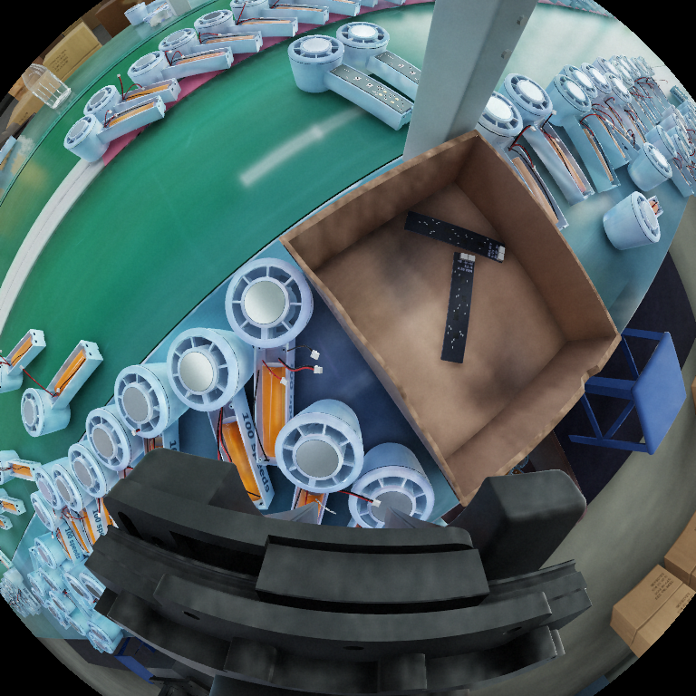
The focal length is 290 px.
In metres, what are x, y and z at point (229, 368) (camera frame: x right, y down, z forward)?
(-0.077, 0.013, 0.181)

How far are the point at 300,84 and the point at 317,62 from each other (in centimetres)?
5.0

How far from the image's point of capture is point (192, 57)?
22.2cm

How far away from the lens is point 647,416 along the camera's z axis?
523 millimetres

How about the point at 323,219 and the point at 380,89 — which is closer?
the point at 323,219

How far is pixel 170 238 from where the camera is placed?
25.0 centimetres

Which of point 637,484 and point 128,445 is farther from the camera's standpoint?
point 637,484

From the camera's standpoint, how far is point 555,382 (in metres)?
0.194

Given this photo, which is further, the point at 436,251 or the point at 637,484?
the point at 637,484

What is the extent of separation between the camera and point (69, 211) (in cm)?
25.7

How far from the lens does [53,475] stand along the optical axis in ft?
0.617

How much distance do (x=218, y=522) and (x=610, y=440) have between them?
1.228 meters

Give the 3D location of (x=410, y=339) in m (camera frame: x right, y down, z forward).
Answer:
(0.050, -0.007, 0.234)

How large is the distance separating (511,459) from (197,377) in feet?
0.714

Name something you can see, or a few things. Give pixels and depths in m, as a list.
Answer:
- fan (196, 60): 0.220 m

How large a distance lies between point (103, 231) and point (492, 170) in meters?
0.422

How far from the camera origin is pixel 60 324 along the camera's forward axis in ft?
0.838

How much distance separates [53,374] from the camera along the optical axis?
255 mm
